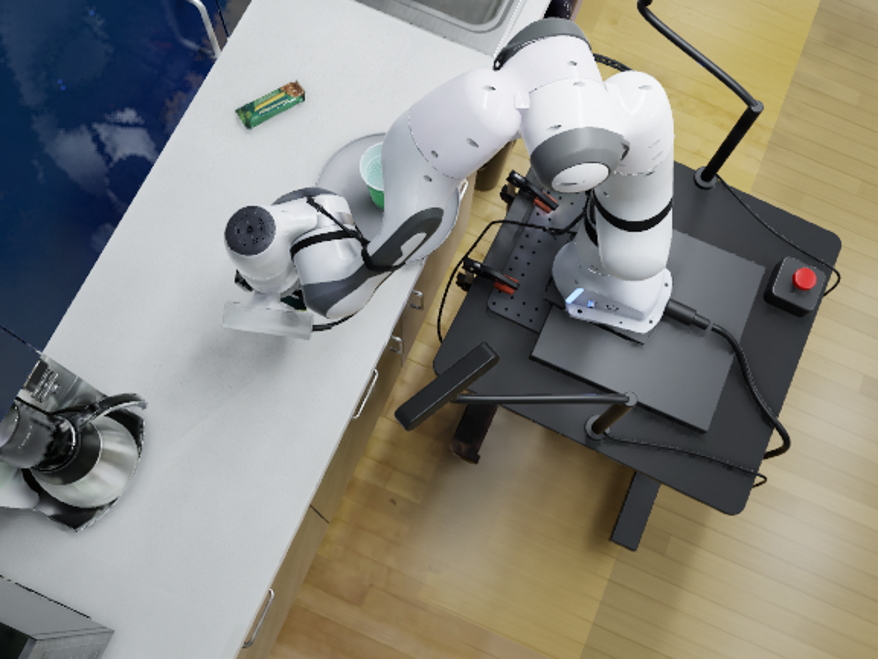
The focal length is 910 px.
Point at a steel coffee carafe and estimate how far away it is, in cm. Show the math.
Location: (118, 458)
Endpoints: (65, 503), (123, 393)
Span in pixels = √((123 - 65)² + (503 - 393)²) = 124 px
Actual span ≈ 20.0 cm
Depth = focal length × actual span / span in pixels = 910 × 20.0 / 124 = 146.8 cm
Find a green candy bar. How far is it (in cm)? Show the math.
Location: (262, 109)
Endpoints: (241, 120), (304, 88)
Span in pixels = √((304 - 241)² + (120 - 88)²) = 71 px
Actual span ≈ 13.3 cm
Depth = focal length × actual span / span in pixels = 910 × 13.3 / 71 = 170.5 cm
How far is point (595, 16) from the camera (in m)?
2.814
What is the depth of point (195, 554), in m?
1.491
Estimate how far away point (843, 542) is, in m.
2.403
